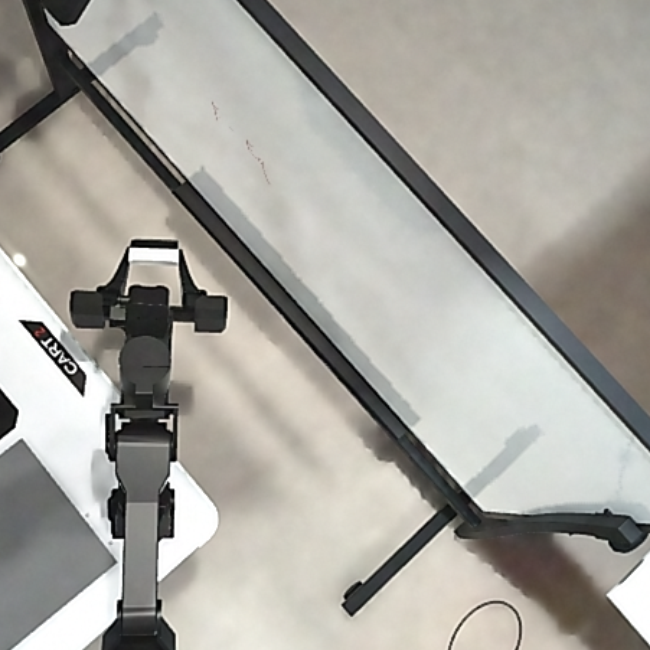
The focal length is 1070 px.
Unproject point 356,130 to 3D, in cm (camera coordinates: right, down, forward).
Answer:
(3.1, -19.1, 104.9)

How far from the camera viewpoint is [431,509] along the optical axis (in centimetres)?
235.5

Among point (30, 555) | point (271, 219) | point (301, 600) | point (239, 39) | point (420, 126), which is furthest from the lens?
point (420, 126)

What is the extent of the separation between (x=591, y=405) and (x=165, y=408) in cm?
46.2

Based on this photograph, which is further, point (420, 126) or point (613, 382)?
point (420, 126)

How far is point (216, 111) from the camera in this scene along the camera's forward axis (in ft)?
4.696

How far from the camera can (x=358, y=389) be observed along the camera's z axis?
1.922 meters

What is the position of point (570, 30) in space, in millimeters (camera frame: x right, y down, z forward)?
(595, -714, 2597)

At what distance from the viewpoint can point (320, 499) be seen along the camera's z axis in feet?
7.617

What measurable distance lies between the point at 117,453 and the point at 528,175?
1575 mm

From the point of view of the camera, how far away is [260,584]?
2.274 m

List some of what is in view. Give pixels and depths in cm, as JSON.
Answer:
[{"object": "grey mat", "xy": [0, 518], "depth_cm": 150.7}, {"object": "whiteboard eraser", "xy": [160, 248], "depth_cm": 128.5}]

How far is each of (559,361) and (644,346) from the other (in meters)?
1.513

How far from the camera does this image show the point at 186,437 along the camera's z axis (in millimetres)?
2299

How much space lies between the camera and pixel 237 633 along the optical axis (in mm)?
2251

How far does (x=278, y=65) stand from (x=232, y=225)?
79.9cm

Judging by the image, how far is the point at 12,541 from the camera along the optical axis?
1505 millimetres

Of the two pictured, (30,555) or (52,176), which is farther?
(52,176)
